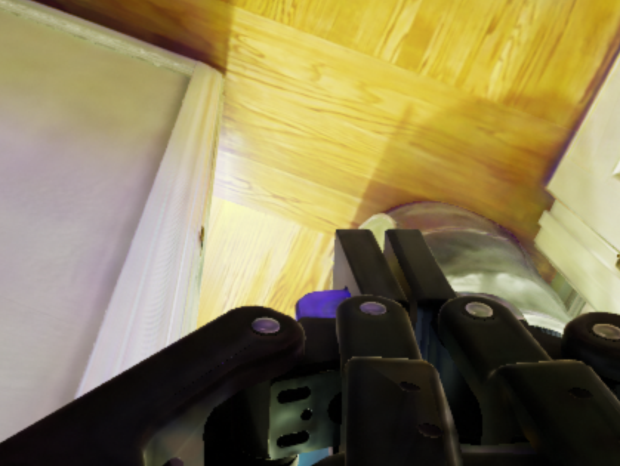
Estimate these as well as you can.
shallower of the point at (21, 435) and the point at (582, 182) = The point at (21, 435).
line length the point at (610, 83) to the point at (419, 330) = 1636 mm.
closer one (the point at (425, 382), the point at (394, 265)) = The point at (425, 382).
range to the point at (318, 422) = 121 mm.
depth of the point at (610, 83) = 1621 mm.
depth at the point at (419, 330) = 137 mm.
